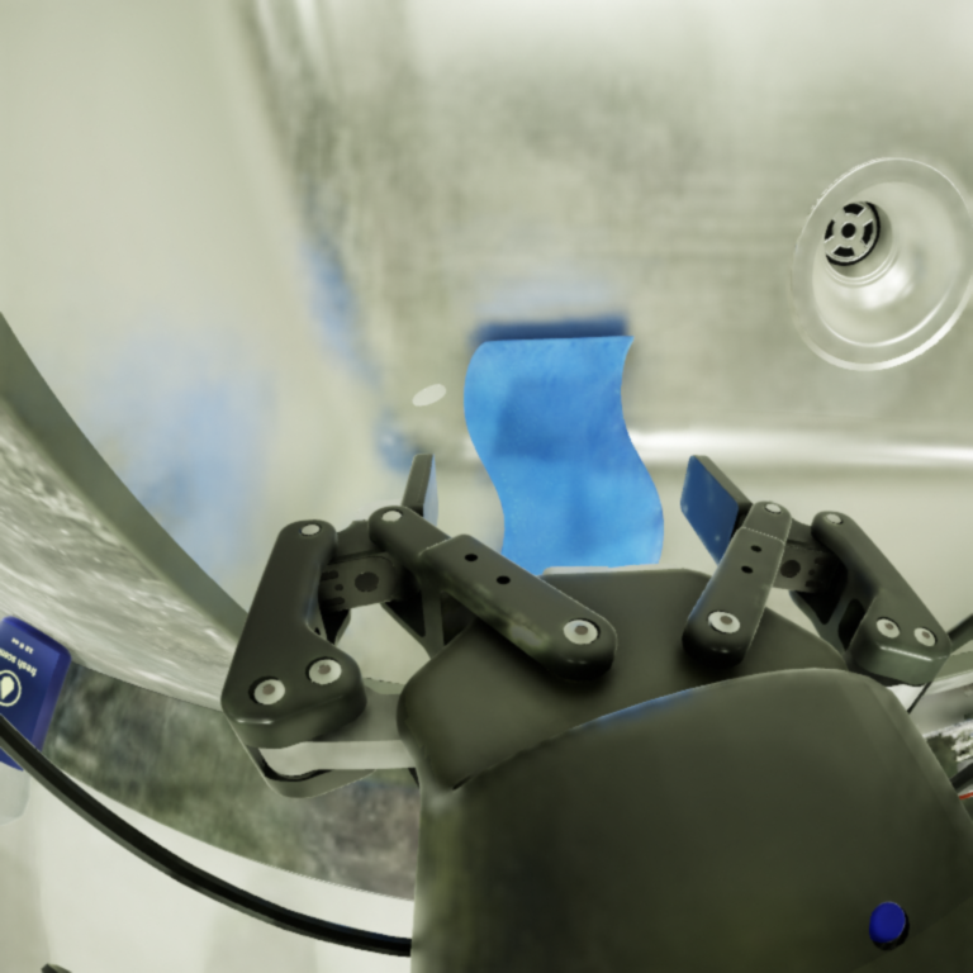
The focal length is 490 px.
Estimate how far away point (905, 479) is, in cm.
22.3
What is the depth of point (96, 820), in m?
0.042
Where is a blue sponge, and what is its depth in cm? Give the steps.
Pixel: (556, 503)
Edges: (484, 466), (632, 442)
Apparent size = sqrt((632 - 484)^2 + (466 - 442)^2) = 150 px
True size: about 6.2 cm
Distance from the camera = focal length * true size / apparent size = 490 * 6.2 / 150 = 20.3 cm
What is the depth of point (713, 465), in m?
0.147
